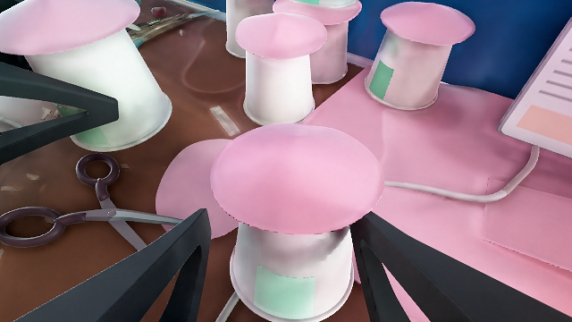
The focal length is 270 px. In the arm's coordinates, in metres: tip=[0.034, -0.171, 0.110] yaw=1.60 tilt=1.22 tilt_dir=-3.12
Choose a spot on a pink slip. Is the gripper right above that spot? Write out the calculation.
Pink slip: pixel (527, 224)
Spot straight below the gripper: (282, 273)
Gap right in the image ≈ 0.162 m
Gap up in the image ≈ 0.022 m
Image right, in the arm's axes = (cos(yaw), sin(yaw)) = (cos(1.60), sin(1.60)) = (-0.029, 1.000)
Image up, in the arm's axes = (-sin(yaw), cos(yaw)) = (-1.000, -0.029)
Move = gap right · image right + gap up · image up = 0.162 · (-0.029, 1.000) + 0.022 · (-1.000, -0.029) = (-0.027, 0.161) m
Target = tip + move = (0.034, -0.171) + (-0.027, 0.161) = (0.007, -0.010) m
Distance to move = √((-0.027)² + 0.161²) = 0.163 m
Lined up (within 0.02 m)? 0.163 ≥ 0.02, so no
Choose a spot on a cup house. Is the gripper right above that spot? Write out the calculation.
Cup house: pixel (290, 102)
Spot straight below the gripper: (282, 273)
Gap right in the image ≈ 0.011 m
Gap up in the image ≈ 0.136 m
Image right, in the arm's axes = (cos(yaw), sin(yaw)) = (cos(1.60), sin(1.60)) = (-0.029, 1.000)
Image up, in the arm's axes = (-sin(yaw), cos(yaw)) = (-1.000, -0.029)
Move = gap right · image right + gap up · image up = 0.011 · (-0.029, 1.000) + 0.136 · (-1.000, -0.029) = (-0.136, 0.007) m
Target = tip + move = (0.034, -0.171) + (-0.136, 0.007) = (-0.102, -0.164) m
Distance to move = √((-0.136)² + 0.007²) = 0.136 m
Lined up (within 0.02 m)? 0.136 ≥ 0.02, so no
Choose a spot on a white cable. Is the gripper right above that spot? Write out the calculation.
White cable: pixel (426, 190)
Spot straight below the gripper: (282, 273)
Gap right in the image ≈ 0.106 m
Gap up in the image ≈ 0.051 m
Image right, in the arm's axes = (cos(yaw), sin(yaw)) = (cos(1.60), sin(1.60)) = (-0.029, 1.000)
Image up, in the arm's axes = (-sin(yaw), cos(yaw)) = (-1.000, -0.029)
Move = gap right · image right + gap up · image up = 0.106 · (-0.029, 1.000) + 0.051 · (-1.000, -0.029) = (-0.054, 0.105) m
Target = tip + move = (0.034, -0.171) + (-0.054, 0.105) = (-0.020, -0.066) m
Distance to move = √((-0.054)² + 0.105²) = 0.118 m
Lined up (within 0.02 m)? 0.118 ≥ 0.02, so no
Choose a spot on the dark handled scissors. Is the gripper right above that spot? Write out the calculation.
Dark handled scissors: pixel (116, 214)
Spot straight below the gripper: (282, 273)
Gap right in the image ≈ -0.114 m
Gap up in the image ≈ 0.042 m
Image right, in the arm's axes = (cos(yaw), sin(yaw)) = (cos(1.60), sin(1.60)) = (-0.029, 1.000)
Image up, in the arm's axes = (-sin(yaw), cos(yaw)) = (-1.000, -0.029)
Move = gap right · image right + gap up · image up = -0.114 · (-0.029, 1.000) + 0.042 · (-1.000, -0.029) = (-0.039, -0.115) m
Target = tip + move = (0.034, -0.171) + (-0.039, -0.115) = (-0.005, -0.286) m
Distance to move = √((-0.039)² + (-0.115)²) = 0.121 m
Lined up (within 0.02 m)? 0.121 ≥ 0.02, so no
